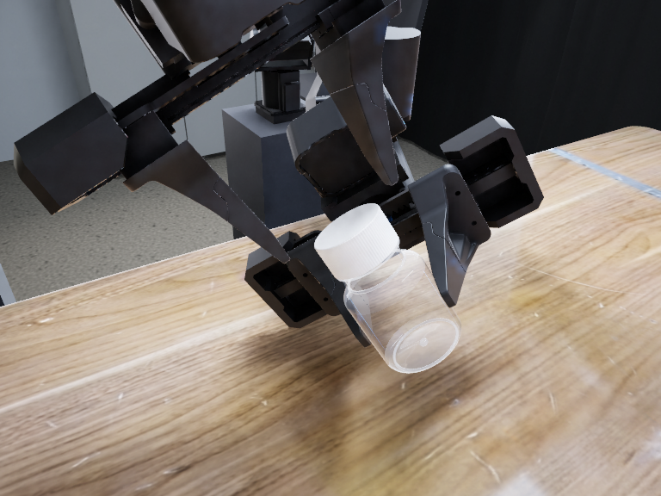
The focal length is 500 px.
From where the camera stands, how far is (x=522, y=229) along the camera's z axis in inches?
20.14

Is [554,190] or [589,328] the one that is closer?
[589,328]

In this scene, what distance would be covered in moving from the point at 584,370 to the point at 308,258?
215 millimetres

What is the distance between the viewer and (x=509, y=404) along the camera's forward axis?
1.070 feet

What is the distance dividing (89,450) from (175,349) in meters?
0.087

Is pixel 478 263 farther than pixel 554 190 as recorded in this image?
No

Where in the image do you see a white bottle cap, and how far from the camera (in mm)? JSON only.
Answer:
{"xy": [344, 239], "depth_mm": 226}

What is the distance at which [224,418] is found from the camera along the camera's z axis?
31.1 cm

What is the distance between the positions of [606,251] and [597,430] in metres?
0.225

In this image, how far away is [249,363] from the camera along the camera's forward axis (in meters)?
0.349

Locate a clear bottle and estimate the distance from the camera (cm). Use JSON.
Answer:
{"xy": [401, 299], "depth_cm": 23.2}

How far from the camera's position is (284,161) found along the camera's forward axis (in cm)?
74.6

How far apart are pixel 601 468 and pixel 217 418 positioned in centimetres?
22.9

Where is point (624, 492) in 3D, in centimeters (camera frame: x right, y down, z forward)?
(16.3, 13.6, 27.8)

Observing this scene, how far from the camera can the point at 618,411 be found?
12.76 inches

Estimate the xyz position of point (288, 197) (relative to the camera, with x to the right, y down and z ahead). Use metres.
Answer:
(-0.066, -0.079, 0.784)

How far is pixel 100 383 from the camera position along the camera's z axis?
0.330 m

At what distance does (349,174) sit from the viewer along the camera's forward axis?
1.028 ft

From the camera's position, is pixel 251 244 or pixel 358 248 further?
pixel 251 244
